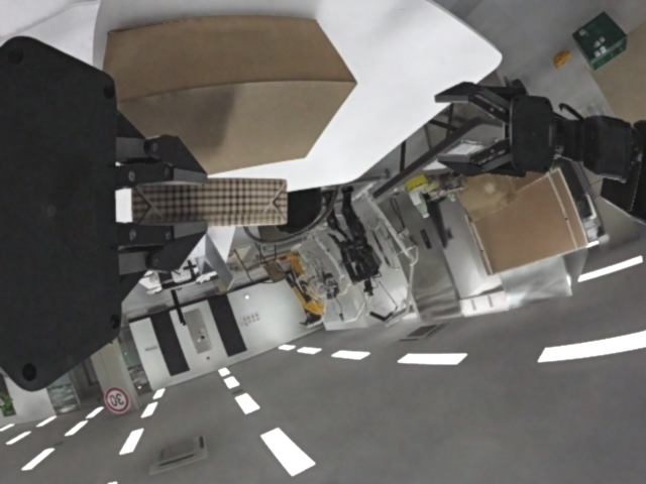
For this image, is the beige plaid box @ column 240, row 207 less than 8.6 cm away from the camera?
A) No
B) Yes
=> A
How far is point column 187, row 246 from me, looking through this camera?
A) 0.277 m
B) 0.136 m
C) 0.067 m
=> B
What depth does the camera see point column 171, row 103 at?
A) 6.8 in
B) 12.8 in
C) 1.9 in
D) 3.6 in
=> A
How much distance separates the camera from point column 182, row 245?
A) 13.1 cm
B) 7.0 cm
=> A
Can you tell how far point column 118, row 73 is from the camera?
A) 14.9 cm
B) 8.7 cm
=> A
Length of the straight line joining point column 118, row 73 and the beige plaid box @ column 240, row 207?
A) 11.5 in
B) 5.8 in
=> B
